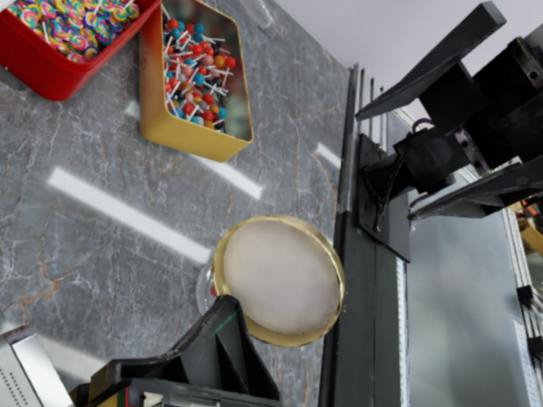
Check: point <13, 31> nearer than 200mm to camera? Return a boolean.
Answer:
false
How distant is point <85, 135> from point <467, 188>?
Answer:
334mm
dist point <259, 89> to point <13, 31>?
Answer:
350mm
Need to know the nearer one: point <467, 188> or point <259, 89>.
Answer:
point <467, 188>
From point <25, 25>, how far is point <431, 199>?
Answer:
736mm
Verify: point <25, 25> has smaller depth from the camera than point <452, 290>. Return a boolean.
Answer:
true
